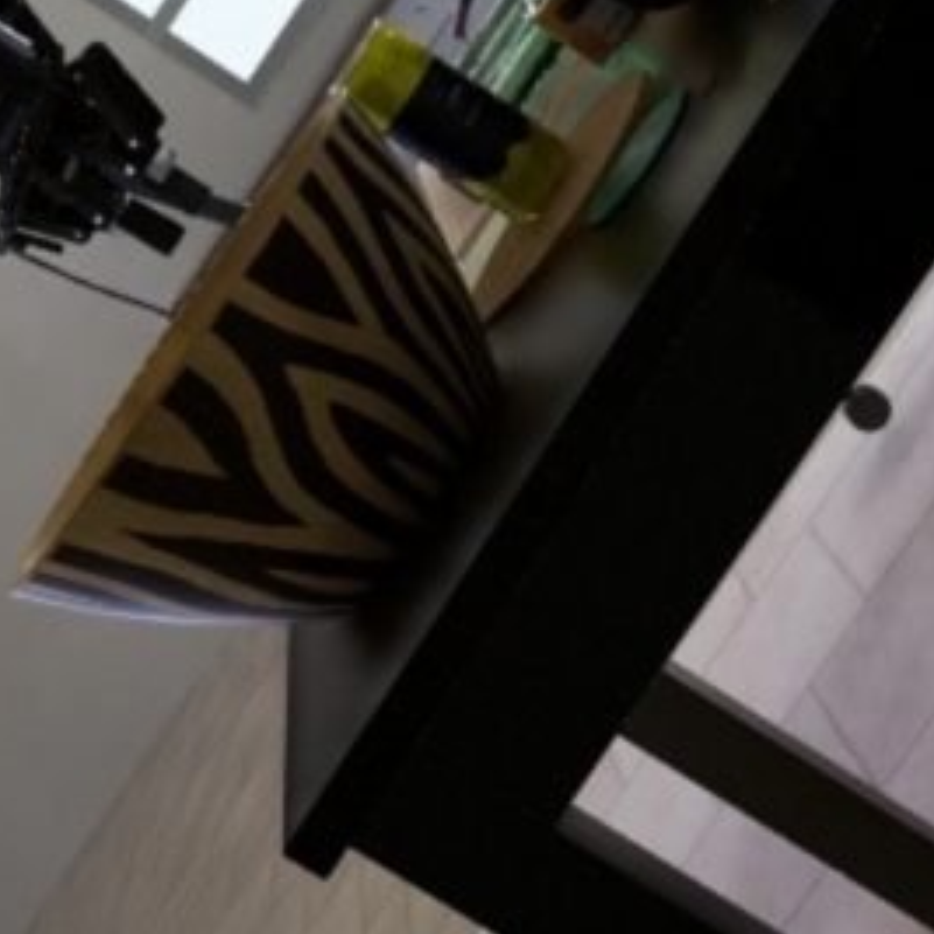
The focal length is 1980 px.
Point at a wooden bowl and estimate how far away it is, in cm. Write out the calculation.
Location: (341, 334)
Edge pixels: (166, 622), (434, 220)
Span in the image = √((434 - 166)² + (622 - 220)²) = 483 px
True span ≈ 23.8 cm
Distance from the camera = focal length · true span / span in the image = 1980 · 23.8 / 483 = 97.6 cm
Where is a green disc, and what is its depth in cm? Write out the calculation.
Location: (662, 127)
Edge pixels: (592, 226), (685, 87)
Span in the image = √((685 - 592)² + (226 - 87)²) = 167 px
True span ≈ 8.8 cm
Distance from the camera = focal length · true span / span in the image = 1980 · 8.8 / 167 = 104.3 cm
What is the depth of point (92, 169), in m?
1.129
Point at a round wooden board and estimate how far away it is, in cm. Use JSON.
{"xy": [491, 288], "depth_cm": 116.6}
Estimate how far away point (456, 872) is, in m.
0.898
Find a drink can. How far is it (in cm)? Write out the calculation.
Location: (487, 166)
Edge pixels: (350, 54), (555, 192)
Span in the image = √((555 - 350)² + (192 - 54)²) = 247 px
True span ≈ 14.4 cm
Distance from the camera = focal length · true span / span in the image = 1980 · 14.4 / 247 = 115.4 cm
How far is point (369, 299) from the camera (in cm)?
93.5
